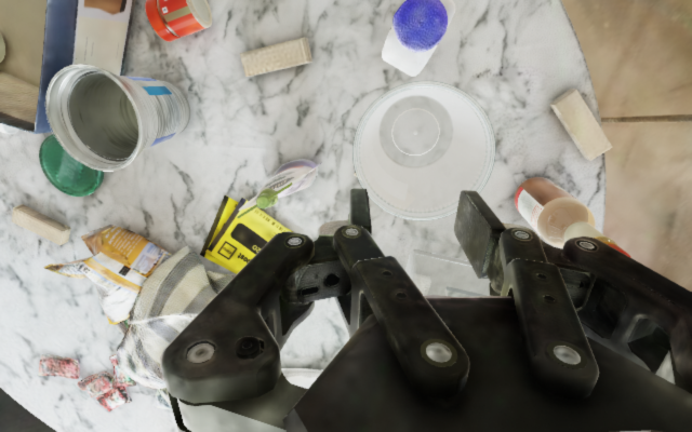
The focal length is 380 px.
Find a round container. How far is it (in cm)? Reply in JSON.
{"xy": [141, 120], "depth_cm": 35.9}
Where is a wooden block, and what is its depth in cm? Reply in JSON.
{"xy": [23, 213], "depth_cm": 53.7}
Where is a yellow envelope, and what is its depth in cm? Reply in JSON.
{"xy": [225, 205], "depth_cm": 50.8}
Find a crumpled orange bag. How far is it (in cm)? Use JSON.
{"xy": [109, 259], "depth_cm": 48.1}
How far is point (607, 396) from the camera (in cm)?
7.4
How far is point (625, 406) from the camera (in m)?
0.07
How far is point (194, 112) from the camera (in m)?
0.47
